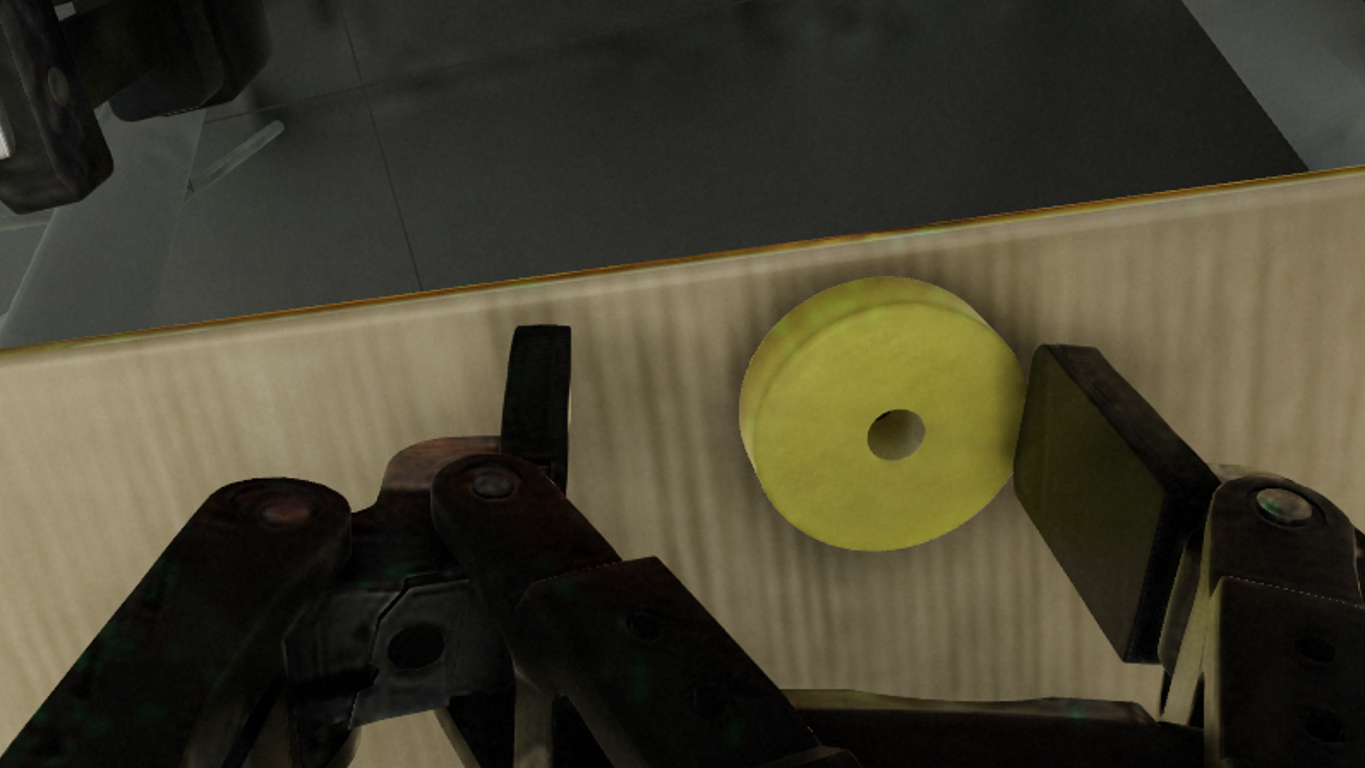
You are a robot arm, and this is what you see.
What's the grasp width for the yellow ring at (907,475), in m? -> Roughly 0.036 m
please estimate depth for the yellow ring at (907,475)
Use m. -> Roughly 0.169 m
